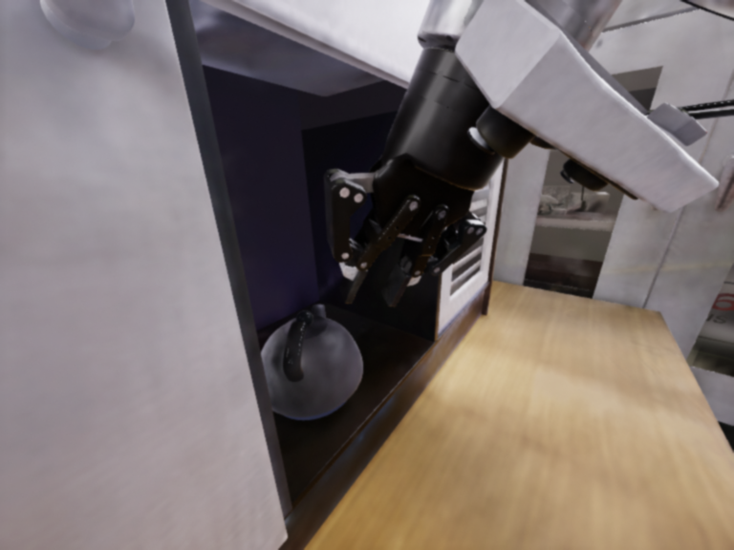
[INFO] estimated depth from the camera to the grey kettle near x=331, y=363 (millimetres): 280
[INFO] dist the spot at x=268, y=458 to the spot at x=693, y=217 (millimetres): 1045
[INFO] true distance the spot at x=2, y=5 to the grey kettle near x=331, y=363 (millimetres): 273
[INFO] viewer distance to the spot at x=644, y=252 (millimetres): 738
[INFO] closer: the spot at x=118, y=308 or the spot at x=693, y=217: spot at x=118, y=308
